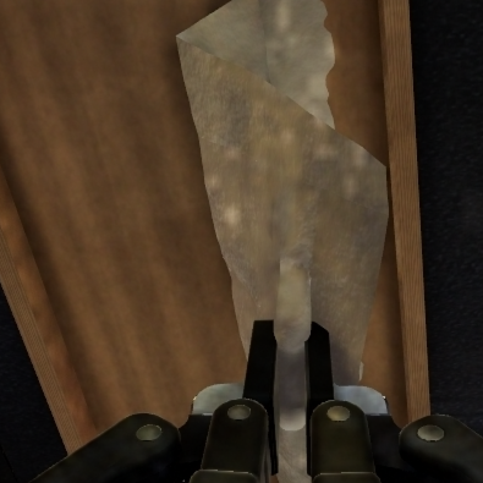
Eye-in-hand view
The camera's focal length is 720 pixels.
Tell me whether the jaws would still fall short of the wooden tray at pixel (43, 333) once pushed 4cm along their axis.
yes

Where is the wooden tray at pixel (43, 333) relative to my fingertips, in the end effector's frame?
left: 10.1cm, down: 4.6cm and forward: 8.0cm

